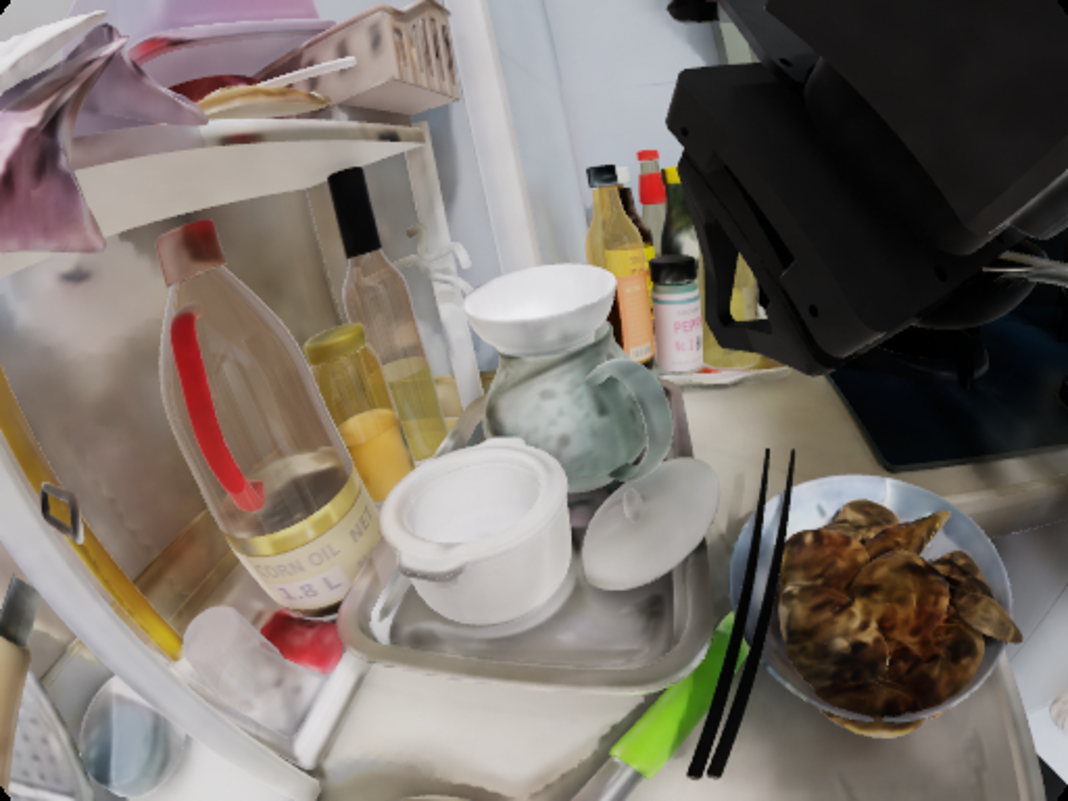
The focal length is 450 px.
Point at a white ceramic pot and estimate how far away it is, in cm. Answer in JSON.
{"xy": [493, 568], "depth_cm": 21.5}
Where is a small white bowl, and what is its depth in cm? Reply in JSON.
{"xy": [537, 311], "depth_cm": 37.2}
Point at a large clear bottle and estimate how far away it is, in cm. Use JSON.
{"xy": [261, 374], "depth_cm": 21.5}
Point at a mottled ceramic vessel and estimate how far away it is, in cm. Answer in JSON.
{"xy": [620, 409], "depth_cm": 30.6}
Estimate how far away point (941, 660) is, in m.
0.123
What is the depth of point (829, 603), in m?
0.177
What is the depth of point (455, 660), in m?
0.195
